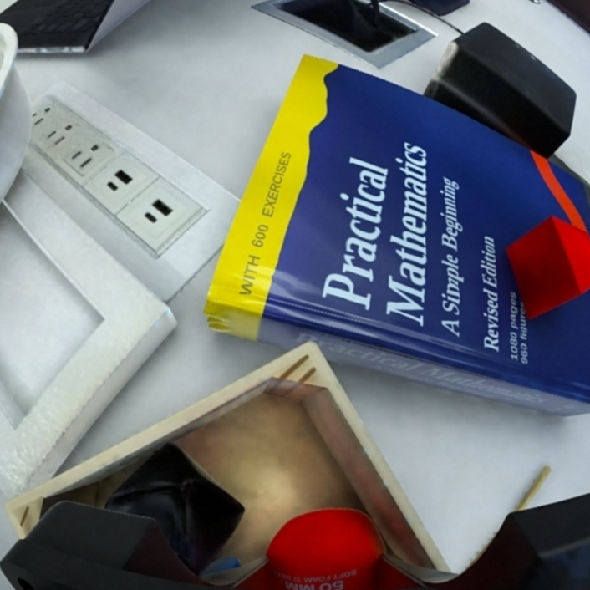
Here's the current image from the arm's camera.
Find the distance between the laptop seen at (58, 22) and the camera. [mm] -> 249 mm
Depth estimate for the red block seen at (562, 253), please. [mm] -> 138 mm
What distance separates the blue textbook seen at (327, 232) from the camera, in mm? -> 158 mm
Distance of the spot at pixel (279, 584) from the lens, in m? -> 0.109 m
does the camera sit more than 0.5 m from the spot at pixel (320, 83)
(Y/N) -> N
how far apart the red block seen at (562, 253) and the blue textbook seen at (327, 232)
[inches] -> 4.4 in
